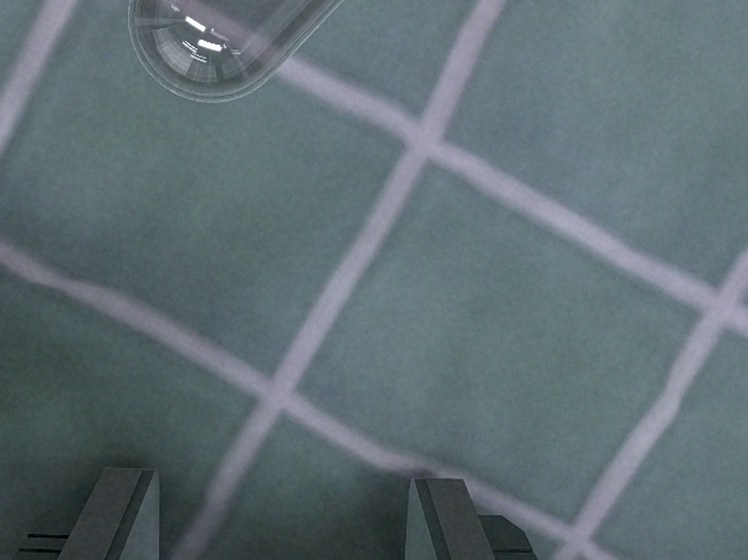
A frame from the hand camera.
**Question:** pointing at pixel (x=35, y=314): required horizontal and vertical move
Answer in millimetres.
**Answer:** The offset is 32 mm left and 31 mm up.

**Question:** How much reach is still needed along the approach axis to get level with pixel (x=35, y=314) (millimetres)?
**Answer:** That'd be 8 mm.

